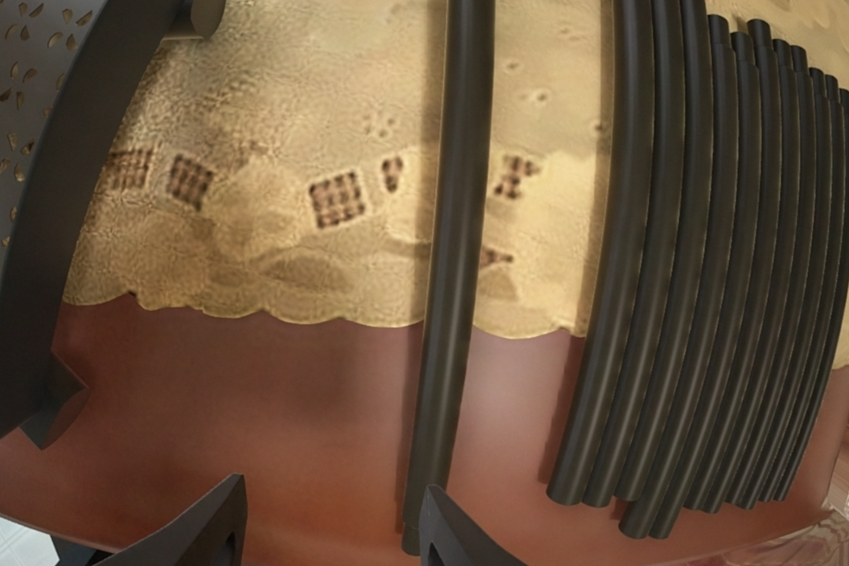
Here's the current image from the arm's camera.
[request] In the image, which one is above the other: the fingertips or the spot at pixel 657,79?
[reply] the spot at pixel 657,79
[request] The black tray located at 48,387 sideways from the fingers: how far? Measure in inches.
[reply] 4.5 in left
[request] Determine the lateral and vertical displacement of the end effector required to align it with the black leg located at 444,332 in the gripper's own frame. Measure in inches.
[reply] 1.4 in right, 1.0 in up
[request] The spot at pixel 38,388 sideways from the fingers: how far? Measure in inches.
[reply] 4.5 in left
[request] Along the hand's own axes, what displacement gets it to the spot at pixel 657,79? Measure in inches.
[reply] 4.8 in right, 4.8 in up, 2.9 in forward
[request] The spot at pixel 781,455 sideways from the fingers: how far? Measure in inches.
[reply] 9.4 in right
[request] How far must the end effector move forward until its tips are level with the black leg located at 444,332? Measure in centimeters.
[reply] 5.0 cm
